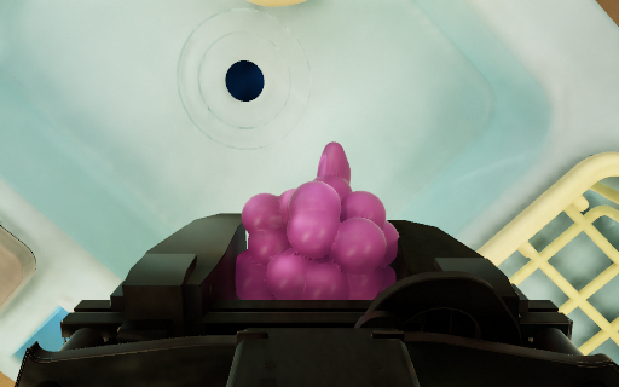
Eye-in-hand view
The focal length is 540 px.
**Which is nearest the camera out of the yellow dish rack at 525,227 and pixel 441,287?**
pixel 441,287

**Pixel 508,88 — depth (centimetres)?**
22 cm

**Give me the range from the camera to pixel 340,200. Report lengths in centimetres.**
13 cm

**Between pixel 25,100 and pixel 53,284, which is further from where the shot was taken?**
pixel 25,100

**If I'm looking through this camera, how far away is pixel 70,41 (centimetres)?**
24 cm

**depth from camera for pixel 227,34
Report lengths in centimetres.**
24 cm

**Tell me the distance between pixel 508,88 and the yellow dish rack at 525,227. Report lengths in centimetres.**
6 cm

